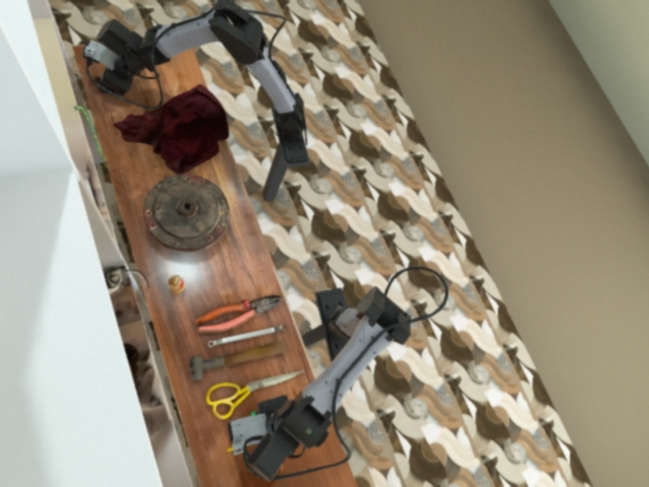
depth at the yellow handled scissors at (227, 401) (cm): 106
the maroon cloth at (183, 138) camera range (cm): 125
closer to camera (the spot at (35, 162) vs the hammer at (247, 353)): spot at (35, 162)
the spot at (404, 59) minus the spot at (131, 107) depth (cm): 106
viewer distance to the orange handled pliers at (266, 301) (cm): 116
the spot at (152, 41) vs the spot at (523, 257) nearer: spot at (152, 41)
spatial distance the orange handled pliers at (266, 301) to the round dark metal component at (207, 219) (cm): 27
